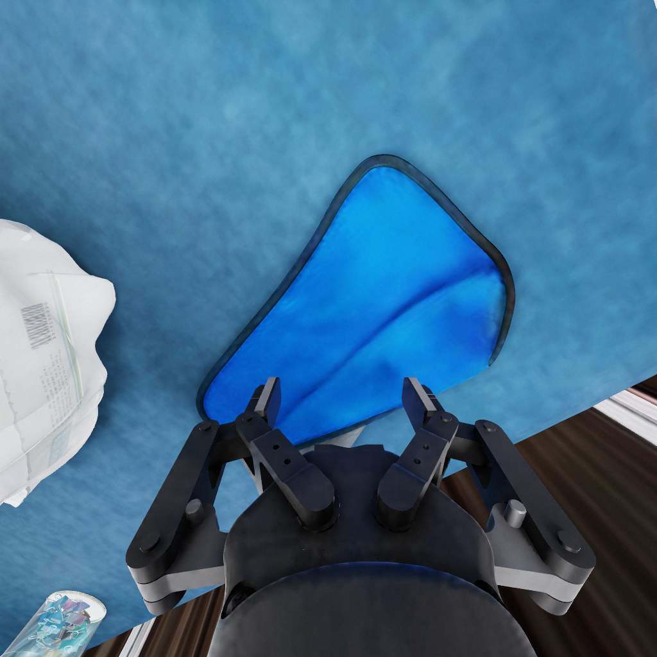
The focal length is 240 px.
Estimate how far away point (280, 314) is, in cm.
20.9
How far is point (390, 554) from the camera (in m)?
0.07
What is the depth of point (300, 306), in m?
0.20
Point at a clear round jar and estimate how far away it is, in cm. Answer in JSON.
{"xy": [74, 627], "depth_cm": 34.4}
